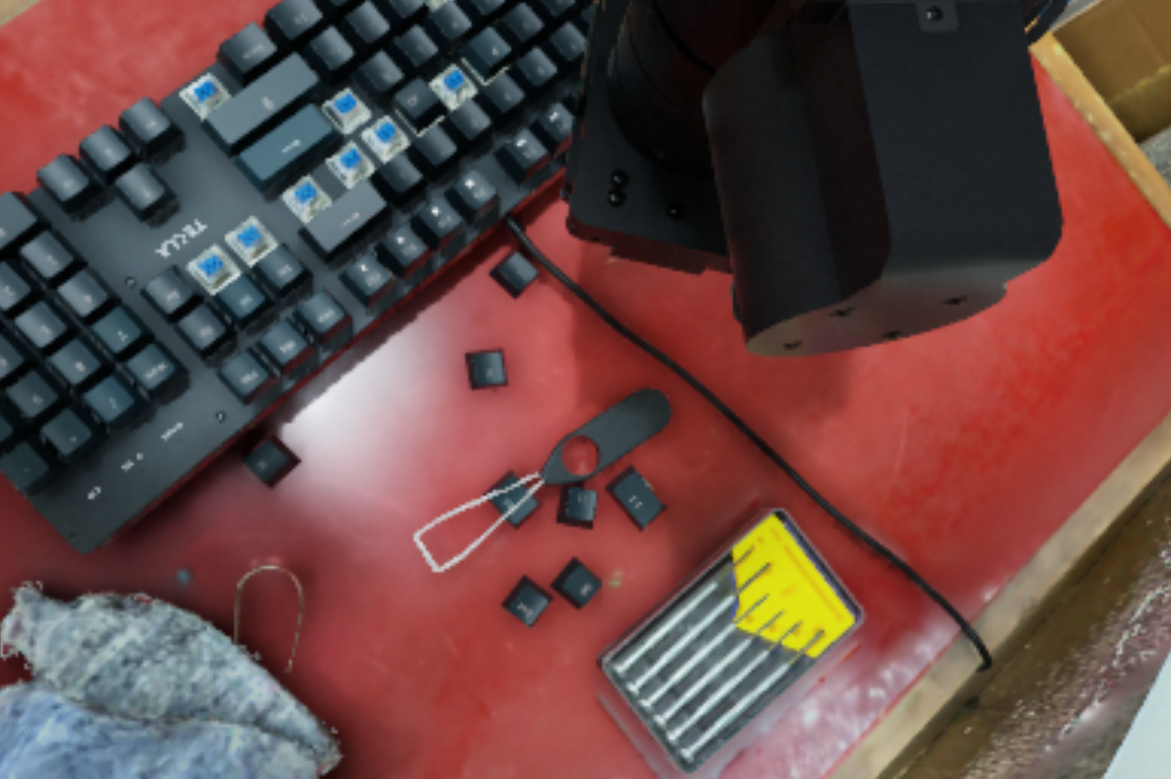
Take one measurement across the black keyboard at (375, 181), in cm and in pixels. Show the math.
True size: about 13.1 cm
Edge pixels: (261, 25), (442, 273)
Size in the image = sqrt((442 - 261)^2 + (273 - 25)^2) = 307 px
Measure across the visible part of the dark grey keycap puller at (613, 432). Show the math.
True size: about 7.8 cm
Edge pixels: (532, 487), (665, 398)
Size in the image = sqrt((665 - 532)^2 + (487 - 398)^2) = 160 px
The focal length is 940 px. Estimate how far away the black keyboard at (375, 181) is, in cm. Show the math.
Depth = focal length * true size / size in the image = 940 * 13.1 / 307 = 40.1 cm
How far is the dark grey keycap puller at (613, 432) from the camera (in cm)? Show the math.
Depth = focal length * true size / size in the image = 940 * 7.8 / 160 = 45.8 cm
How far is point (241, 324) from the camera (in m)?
0.38
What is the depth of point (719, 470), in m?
0.46
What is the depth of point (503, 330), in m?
0.44
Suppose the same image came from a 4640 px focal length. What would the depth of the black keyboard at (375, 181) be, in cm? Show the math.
Depth = focal length * true size / size in the image = 4640 * 13.1 / 307 = 198.0 cm
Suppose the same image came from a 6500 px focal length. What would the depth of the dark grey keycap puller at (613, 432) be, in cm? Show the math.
Depth = focal length * true size / size in the image = 6500 * 7.8 / 160 = 316.9 cm
